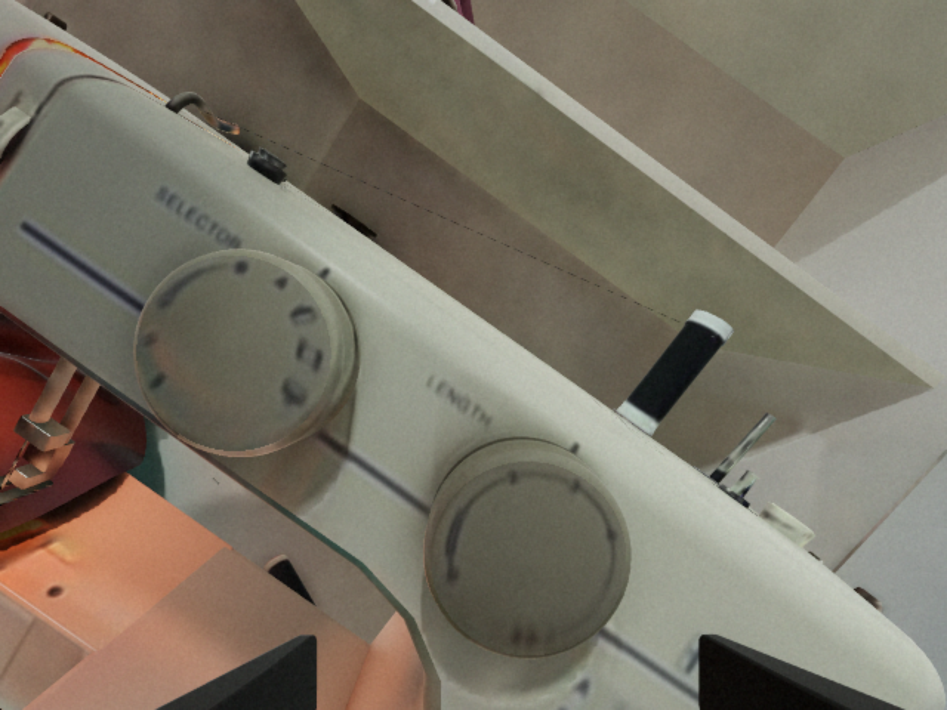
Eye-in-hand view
Input: Tell me the distance from the viewpoint to the black thread spool at (693, 360).
a: 4.3 centimetres b: 8.4 centimetres c: 2.2 centimetres d: 16.7 centimetres
Output: d: 16.7 centimetres
Input: Across and up/down, how far is the black thread spool at (693, 360) from where the TCP is pointing?
a: 8.8 centimetres to the right and 5.3 centimetres up b: 8.8 centimetres to the left and 5.3 centimetres down c: 8.8 centimetres to the right and 5.3 centimetres down d: 8.8 centimetres to the left and 5.3 centimetres up
Output: a: 8.8 centimetres to the right and 5.3 centimetres up
Input: how far should the hand go to the side and up or down to be in front of pixel (39, 207)
a: 11.0 centimetres to the left and 9.0 centimetres up b: 11.0 centimetres to the right and 9.0 centimetres up c: 11.0 centimetres to the right and 9.0 centimetres down d: 11.0 centimetres to the left and 9.0 centimetres down
Output: a: 11.0 centimetres to the left and 9.0 centimetres up
Input: How far should the fingers shift up or down, in the wrist frame, to be in line with pixel (311, 440)?
a: 3.4 centimetres up b: 3.4 centimetres down
Output: a: 3.4 centimetres up
Input: Going 1.3 centimetres along the direction the fingers point: short of pixel (311, 440) still?
a: Yes b: No
Output: a: Yes
Input: If I'm the end effector, what's the offset to pixel (614, 688) from my fingertips?
a: 2.8 centimetres to the right, 2.5 centimetres down and 2.7 centimetres forward b: 2.8 centimetres to the left, 2.5 centimetres down and 2.7 centimetres forward c: 2.8 centimetres to the left, 2.5 centimetres up and 2.7 centimetres forward d: 2.8 centimetres to the right, 2.5 centimetres up and 2.7 centimetres forward
Output: a: 2.8 centimetres to the right, 2.5 centimetres down and 2.7 centimetres forward
Input: How far is it, along the gripper's heading, from the fingertips to pixel (39, 207)?
a: 1.4 centimetres b: 2.6 centimetres
Output: b: 2.6 centimetres
